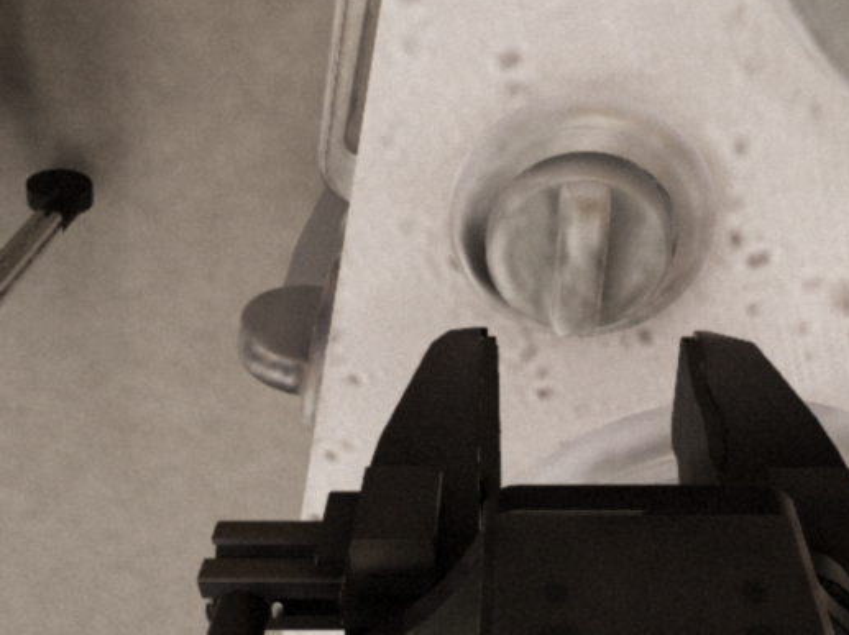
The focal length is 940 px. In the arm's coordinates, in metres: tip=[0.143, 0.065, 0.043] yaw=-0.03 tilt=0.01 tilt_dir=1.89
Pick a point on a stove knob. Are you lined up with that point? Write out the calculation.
Stove knob: at (582, 228)
Going straight down, the gripper lands at: (581, 303)
Offset right in the image ≈ 0.000 m
Offset up in the image ≈ 0.015 m
Image right, in the arm's axes = (cos(yaw), sin(yaw)) = (cos(-0.03), sin(-0.03)) = (1.000, -0.030)
Image up, in the arm's axes = (-sin(yaw), cos(yaw)) = (0.030, 1.000)
Move = offset right × image right + offset up × image up = 0.000 × (1.000, -0.030) + 0.015 × (0.030, 1.000) = (0.000, 0.015) m
Goal = tip + move = (0.143, 0.065) + (0.000, 0.015) = (0.143, 0.080) m
Length of the move = √(0.000² + 0.015²) = 0.015 m
Lined up (within 0.02 m)? 0.015 < 0.02, so yes
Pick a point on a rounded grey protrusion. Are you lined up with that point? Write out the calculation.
Rounded grey protrusion: at (288, 356)
Going straight down, the gripper lands at: (581, 303)
Offset right in the image ≈ -0.075 m
Offset up in the image ≈ -0.058 m
Image right, in the arm's axes = (cos(yaw), sin(yaw)) = (cos(-0.03), sin(-0.03)) = (1.000, -0.030)
Image up, in the arm's axes = (-sin(yaw), cos(yaw)) = (0.030, 1.000)
Move = offset right × image right + offset up × image up = -0.075 × (1.000, -0.030) + (-0.058) × (0.030, 1.000) = (-0.077, -0.056) m
Goal = tip + move = (0.143, 0.065) + (-0.077, -0.056) = (0.066, 0.009) m
Length of the move = √((-0.077)² + (-0.056)²) = 0.095 m
Lined up (within 0.02 m)? 0.095 ≥ 0.02, so no
